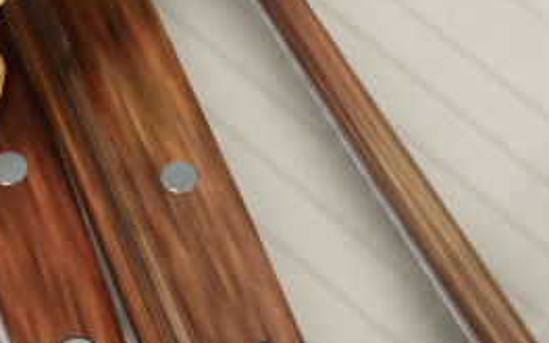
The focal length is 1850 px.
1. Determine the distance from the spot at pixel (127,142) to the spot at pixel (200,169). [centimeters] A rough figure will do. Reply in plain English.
Close to 1 centimeter.
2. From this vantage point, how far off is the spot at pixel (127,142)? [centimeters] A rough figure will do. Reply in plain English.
That's 24 centimeters.
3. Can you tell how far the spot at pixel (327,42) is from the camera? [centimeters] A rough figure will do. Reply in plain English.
The spot at pixel (327,42) sits about 25 centimeters away.
